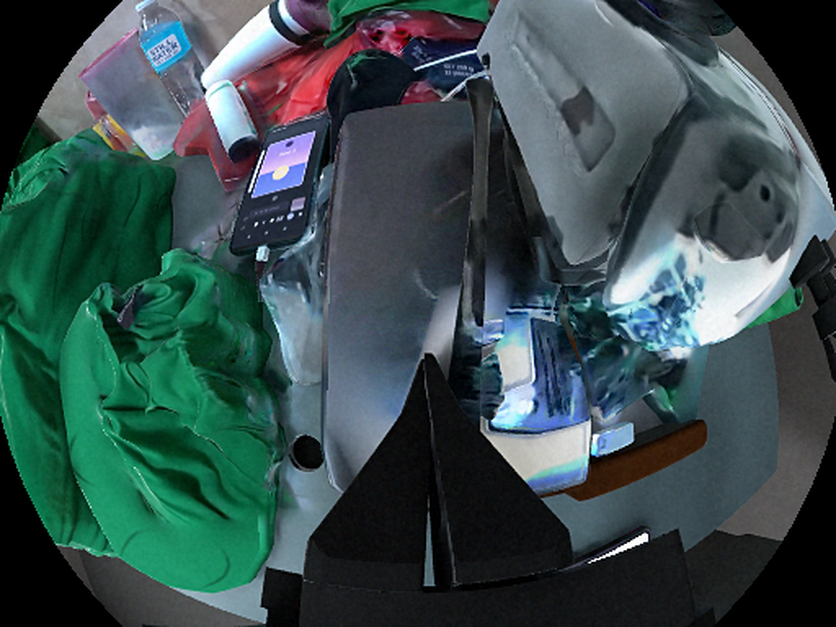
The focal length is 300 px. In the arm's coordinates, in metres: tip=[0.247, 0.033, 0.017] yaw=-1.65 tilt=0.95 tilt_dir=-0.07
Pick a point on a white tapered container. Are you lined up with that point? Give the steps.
White tapered container: pixel (262, 33)
Where the gripper would land if lowered vertically: (425, 369)
Offset right in the picture ≈ -0.175 m
Offset up in the picture ≈ 0.335 m
Picture right, in the arm's axes = (cos(yaw), sin(yaw)) = (cos(-1.65), sin(-1.65)) = (-0.079, -0.997)
Picture up, in the arm's axes = (-sin(yaw), cos(yaw)) = (0.997, -0.079)
Move = offset right * picture right + offset up * picture up = -0.175 * (-0.079, -0.997) + 0.335 * (0.997, -0.079) = (0.348, 0.148) m
Target = tip + move = (0.247, 0.033) + (0.348, 0.148) = (0.595, 0.181) m
Length of the move = sqrt(0.348^2 + 0.148^2) = 0.378 m
Lined up (within 0.02 m)? 0.378 >= 0.02, so no
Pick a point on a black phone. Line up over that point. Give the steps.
Black phone: pixel (275, 203)
Where the gripper would land if lowered vertically: (425, 369)
Offset right in the picture ≈ -0.124 m
Offset up in the picture ≈ 0.139 m
Picture right, in the arm's axes = (cos(yaw), sin(yaw)) = (cos(-1.65), sin(-1.65)) = (-0.079, -0.997)
Picture up, in the arm's axes = (-sin(yaw), cos(yaw)) = (0.997, -0.079)
Move = offset right * picture right + offset up * picture up = -0.124 * (-0.079, -0.997) + 0.139 * (0.997, -0.079) = (0.148, 0.113) m
Target = tip + move = (0.247, 0.033) + (0.148, 0.113) = (0.395, 0.146) m
Length of the move = sqrt(0.148^2 + 0.113^2) = 0.186 m
Lined up to begin with (within 0.02 m)? 0.186 >= 0.02, so no
